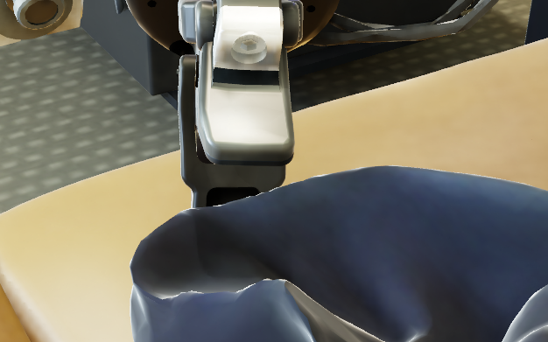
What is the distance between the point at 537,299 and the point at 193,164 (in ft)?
0.507

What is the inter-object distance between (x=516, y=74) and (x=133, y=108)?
2.940 ft

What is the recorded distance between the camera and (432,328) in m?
0.254

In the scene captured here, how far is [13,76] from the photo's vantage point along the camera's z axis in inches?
57.03

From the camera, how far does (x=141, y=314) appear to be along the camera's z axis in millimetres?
266

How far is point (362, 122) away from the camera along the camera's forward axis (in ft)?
1.634

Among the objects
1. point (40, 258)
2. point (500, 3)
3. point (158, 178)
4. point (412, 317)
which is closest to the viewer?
point (412, 317)

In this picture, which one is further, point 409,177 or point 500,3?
point 500,3

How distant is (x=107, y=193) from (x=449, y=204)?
0.768 ft

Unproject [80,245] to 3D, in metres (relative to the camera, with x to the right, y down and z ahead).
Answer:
(-0.077, 0.030, 0.442)

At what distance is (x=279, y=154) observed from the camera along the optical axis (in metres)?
0.269

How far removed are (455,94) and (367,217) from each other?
24.9cm

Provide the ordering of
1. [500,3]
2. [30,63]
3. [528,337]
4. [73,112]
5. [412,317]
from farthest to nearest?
[500,3]
[30,63]
[73,112]
[412,317]
[528,337]

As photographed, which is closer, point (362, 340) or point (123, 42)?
point (362, 340)

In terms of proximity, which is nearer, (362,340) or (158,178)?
(362,340)

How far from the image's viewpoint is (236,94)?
279mm

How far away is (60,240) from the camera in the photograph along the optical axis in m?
0.448

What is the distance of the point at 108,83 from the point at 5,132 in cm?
16.3

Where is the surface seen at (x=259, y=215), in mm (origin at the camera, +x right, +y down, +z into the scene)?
(-4, 11, 285)

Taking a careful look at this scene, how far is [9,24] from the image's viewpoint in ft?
1.391

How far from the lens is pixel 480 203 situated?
0.862 feet

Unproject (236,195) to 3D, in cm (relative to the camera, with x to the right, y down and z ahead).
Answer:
(-1.3, 0.8, 37.4)

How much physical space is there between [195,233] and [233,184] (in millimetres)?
82
